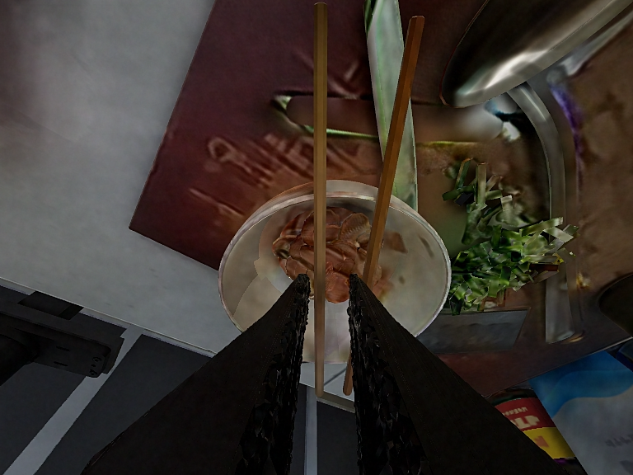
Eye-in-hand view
As the crow flies, the chopstick @ (317,138) to the wooden chopsticks @ (391,156) is 0.03 metres.
As the crow flies, point (40,156) to the chopped green vegetables @ (470,276) is 0.36 metres.
As the crow flies, point (504,166) to point (52,444) is 1.20 metres.
As the crow flies, point (460,362) to point (35,21) is 0.49 metres.
As the crow flies, point (391,62) to point (550,316) is 0.30 metres.
Relative to the camera, the chopstick @ (317,138) sits at a depth of 0.09 metres.
The distance from the camera to the wooden chopsticks @ (391,156) is 0.09 metres.
